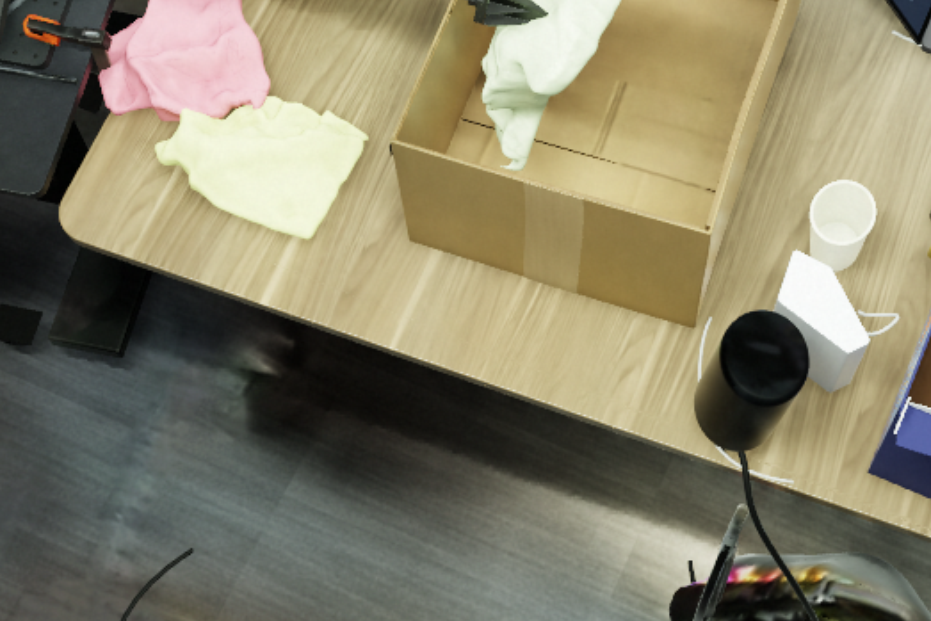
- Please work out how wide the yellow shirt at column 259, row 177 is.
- ~0.21 meters
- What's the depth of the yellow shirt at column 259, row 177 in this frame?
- ~2.28 meters
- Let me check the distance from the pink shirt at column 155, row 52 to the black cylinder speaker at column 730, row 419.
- ~0.83 meters
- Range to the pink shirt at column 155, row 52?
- ~2.33 meters
